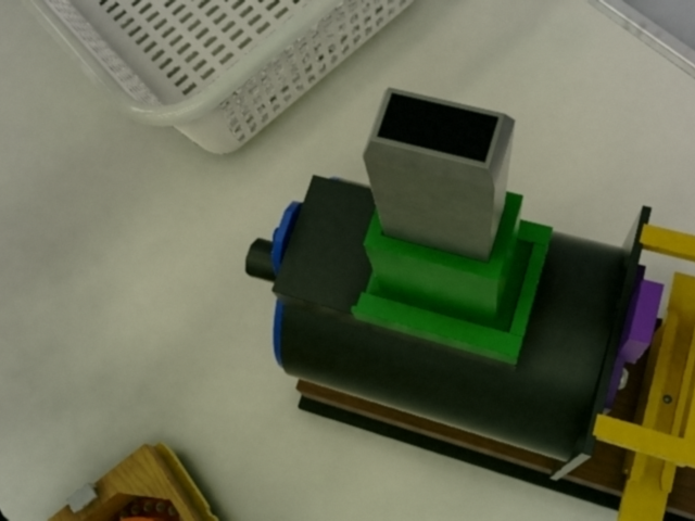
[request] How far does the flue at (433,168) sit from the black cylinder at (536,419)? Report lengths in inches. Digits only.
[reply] 7.0
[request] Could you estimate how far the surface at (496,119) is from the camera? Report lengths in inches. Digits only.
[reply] 8.7
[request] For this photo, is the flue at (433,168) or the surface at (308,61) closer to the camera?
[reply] flue at (433,168)
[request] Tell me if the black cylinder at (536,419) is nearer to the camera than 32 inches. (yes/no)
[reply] yes
